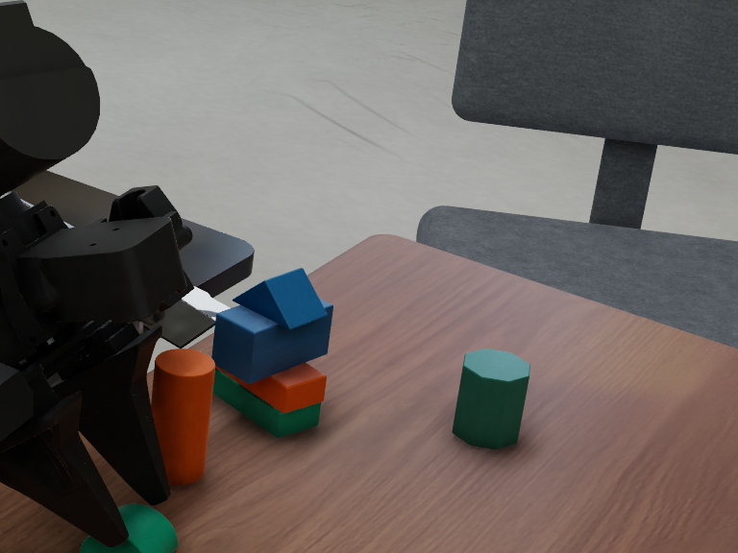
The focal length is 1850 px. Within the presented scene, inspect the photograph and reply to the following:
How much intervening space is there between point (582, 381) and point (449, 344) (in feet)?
0.27

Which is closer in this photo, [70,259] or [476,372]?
[70,259]

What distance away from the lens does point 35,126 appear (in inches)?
28.52

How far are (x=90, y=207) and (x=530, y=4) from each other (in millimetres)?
857

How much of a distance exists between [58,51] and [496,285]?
0.48 meters

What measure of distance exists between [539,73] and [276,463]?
1.20m

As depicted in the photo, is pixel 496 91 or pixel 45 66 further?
pixel 496 91

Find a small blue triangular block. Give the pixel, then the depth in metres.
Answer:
(297, 306), 0.937 metres

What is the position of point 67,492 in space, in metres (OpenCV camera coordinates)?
(-0.130, 0.093, 0.797)

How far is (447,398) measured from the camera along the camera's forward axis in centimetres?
101.4

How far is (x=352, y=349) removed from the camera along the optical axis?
1.05 meters

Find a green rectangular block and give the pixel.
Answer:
(235, 394)

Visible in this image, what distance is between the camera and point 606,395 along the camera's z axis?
1.04m

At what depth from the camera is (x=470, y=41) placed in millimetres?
2050

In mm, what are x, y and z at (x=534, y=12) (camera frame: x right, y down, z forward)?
(182, -291, 2030)

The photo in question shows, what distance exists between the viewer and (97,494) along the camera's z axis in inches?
31.34

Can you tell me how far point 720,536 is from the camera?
917mm

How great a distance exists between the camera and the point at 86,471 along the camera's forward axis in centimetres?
79.3
